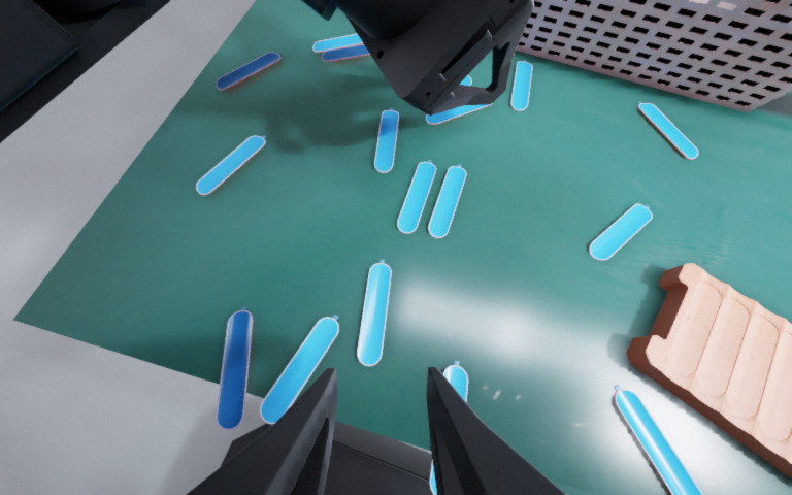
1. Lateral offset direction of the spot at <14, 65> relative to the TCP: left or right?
Left.
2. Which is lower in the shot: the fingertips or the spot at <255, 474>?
The spot at <255, 474>.
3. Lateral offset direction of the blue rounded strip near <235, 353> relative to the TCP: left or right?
Left.
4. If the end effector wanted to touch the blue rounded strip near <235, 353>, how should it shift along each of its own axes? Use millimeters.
Left 85 mm, down 33 mm and forward 54 mm.
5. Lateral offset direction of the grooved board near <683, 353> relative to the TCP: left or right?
Right.
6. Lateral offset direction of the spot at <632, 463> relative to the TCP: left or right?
Right.
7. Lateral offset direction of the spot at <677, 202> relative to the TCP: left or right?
Right.
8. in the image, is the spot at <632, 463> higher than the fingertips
No.
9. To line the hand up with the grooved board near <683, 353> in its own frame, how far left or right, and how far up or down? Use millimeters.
Right 165 mm and down 29 mm.
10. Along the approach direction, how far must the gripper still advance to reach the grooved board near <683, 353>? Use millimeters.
45 mm.
